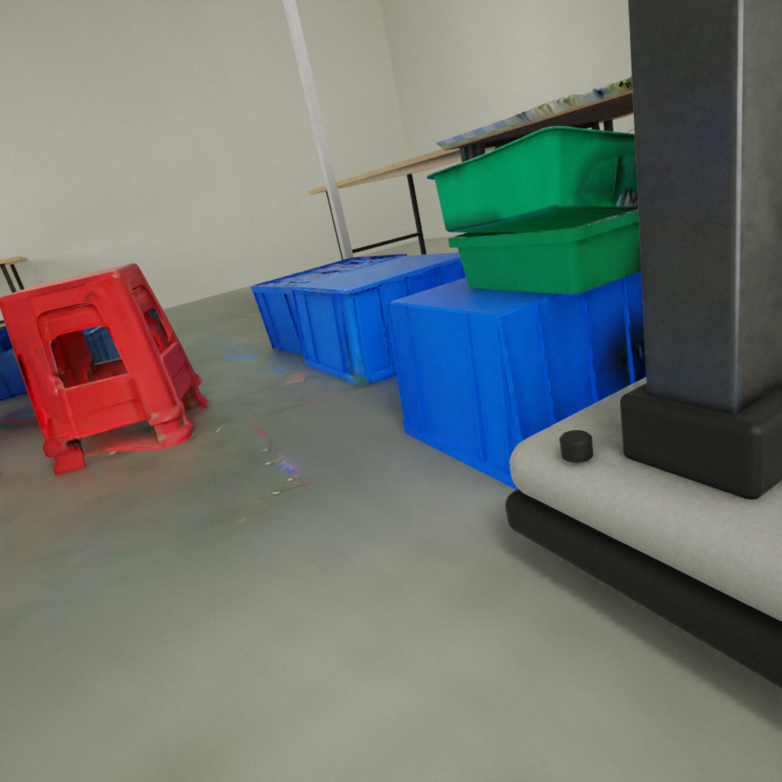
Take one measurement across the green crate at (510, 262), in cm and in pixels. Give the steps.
True span ~ 12.0 cm
Edge pixels: (544, 230), (553, 294)
Apparent span = sqrt((553 - 544)**2 + (294 - 230)**2) = 65 px
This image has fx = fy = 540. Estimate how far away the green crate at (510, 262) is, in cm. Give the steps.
Depth = focal length * true span / apparent span = 540 * 12.0 / 65 = 99.7 cm
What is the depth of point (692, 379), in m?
0.57
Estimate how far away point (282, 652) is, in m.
0.76
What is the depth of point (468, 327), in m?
1.01
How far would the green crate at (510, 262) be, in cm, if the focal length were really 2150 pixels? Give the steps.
Depth = focal length * true span / apparent span = 2150 * 12.0 / 65 = 396.9 cm
